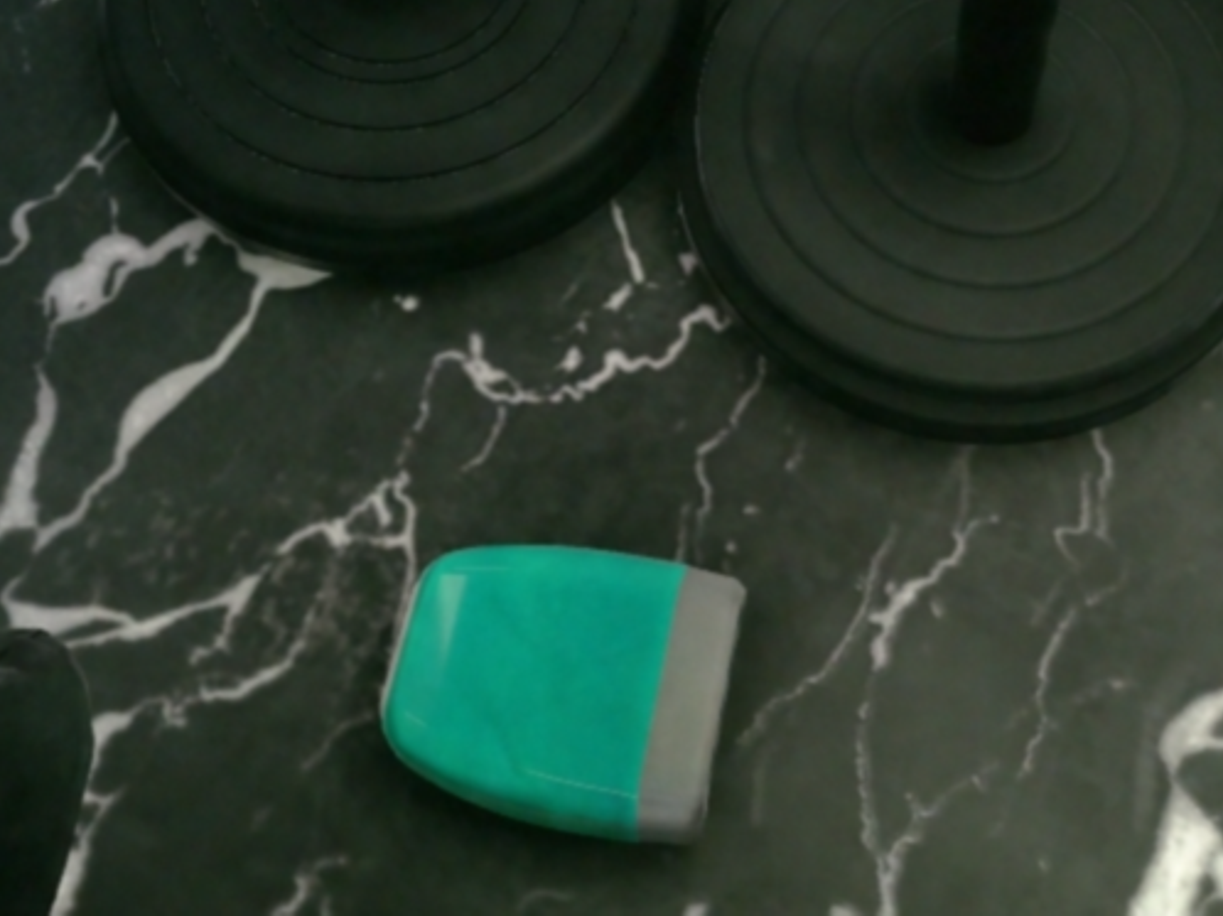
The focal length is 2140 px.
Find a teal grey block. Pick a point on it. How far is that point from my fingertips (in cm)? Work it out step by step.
Where the fingertips would meet: pixel (717, 624), depth ≈ 14.6 cm
Teal grey block: pixel (627, 750), depth ≈ 33.5 cm
Forward = object depth - fingertip depth = 33.5 - 14.6 = 18.9 cm
Right of the fingertips ≈ -2.1 cm
Down from the fingertips ≈ 4.1 cm
Distance = √(forward² + right² + down²) = √(18.9² + (-2.1)² + 4.1²) = 19.5 cm
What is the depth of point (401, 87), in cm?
38.6
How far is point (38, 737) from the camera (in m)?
0.143
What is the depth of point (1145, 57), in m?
0.389
